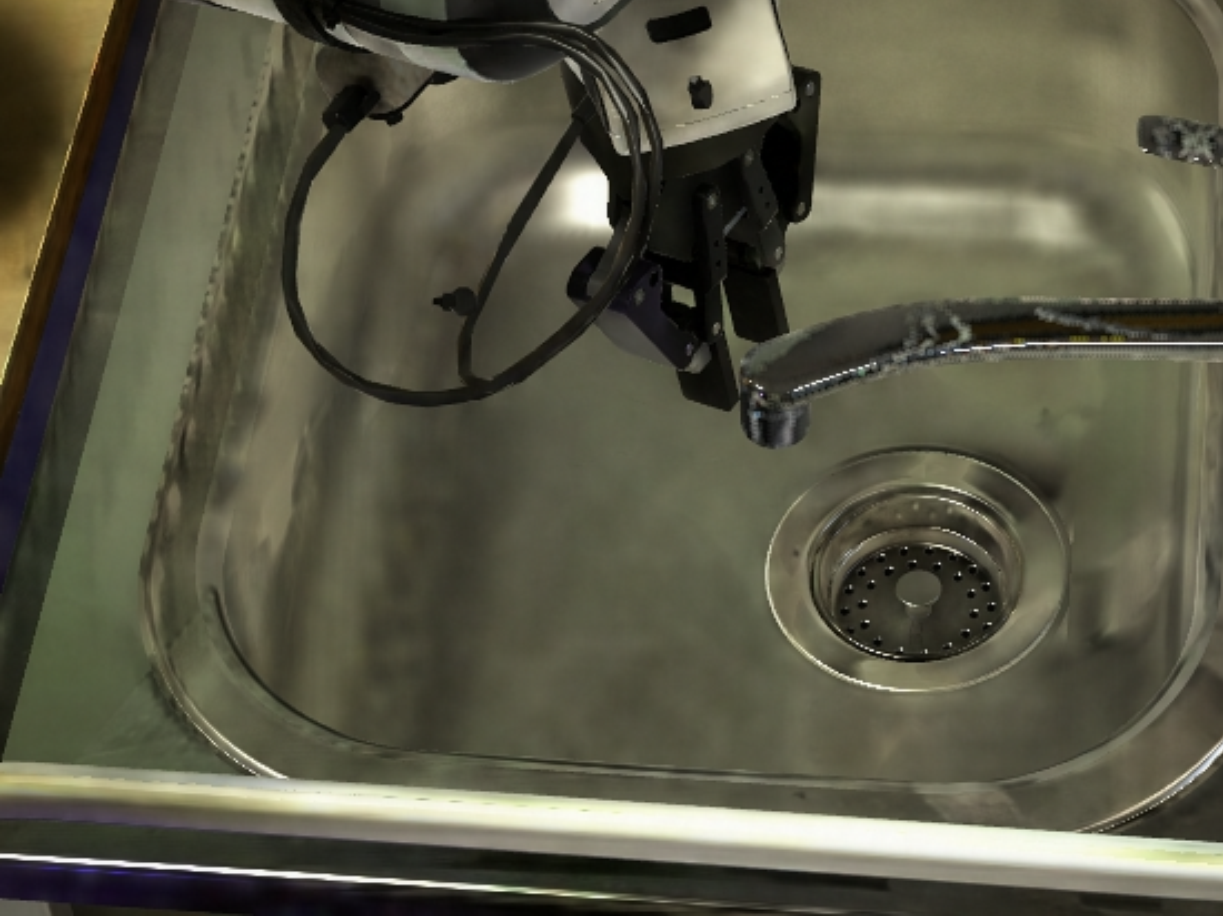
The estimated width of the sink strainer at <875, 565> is 0.08 m.
